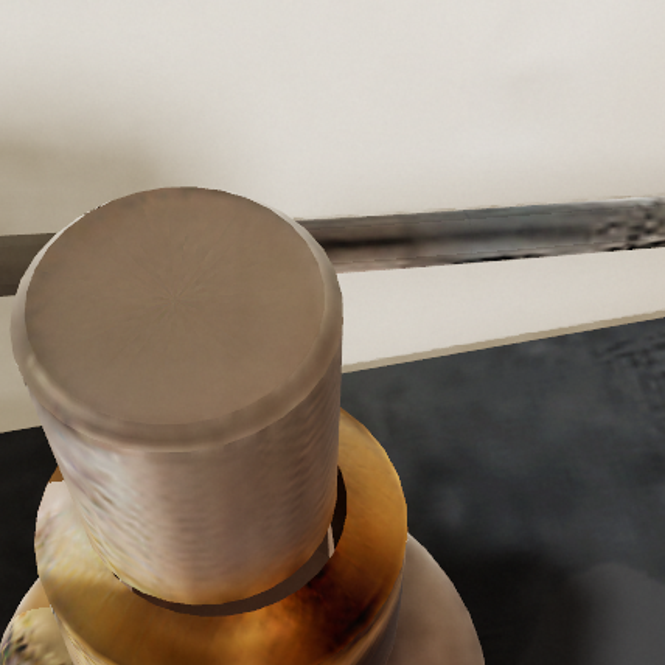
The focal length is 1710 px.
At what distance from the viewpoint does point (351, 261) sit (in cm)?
16.3

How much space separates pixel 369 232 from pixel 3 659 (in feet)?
0.218

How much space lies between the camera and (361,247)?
163mm

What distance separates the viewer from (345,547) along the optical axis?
9.1 cm

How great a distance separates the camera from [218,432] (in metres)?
0.076

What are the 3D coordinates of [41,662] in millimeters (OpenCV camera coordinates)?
(-18, 21, 106)

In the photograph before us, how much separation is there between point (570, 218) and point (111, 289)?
0.097 meters

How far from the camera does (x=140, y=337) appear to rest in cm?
7.8

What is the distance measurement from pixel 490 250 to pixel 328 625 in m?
0.084

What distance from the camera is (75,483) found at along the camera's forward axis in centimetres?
8.3

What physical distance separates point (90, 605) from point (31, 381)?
0.056 feet

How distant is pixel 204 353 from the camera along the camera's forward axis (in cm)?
7.8

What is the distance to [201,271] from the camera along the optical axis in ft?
0.265

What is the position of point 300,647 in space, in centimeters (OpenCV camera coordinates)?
(-0.2, 1.6, 8.9)

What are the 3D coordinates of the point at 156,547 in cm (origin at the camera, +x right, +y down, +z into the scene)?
(-0.9, 1.1, 8.4)

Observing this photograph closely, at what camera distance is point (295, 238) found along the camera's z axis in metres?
0.082
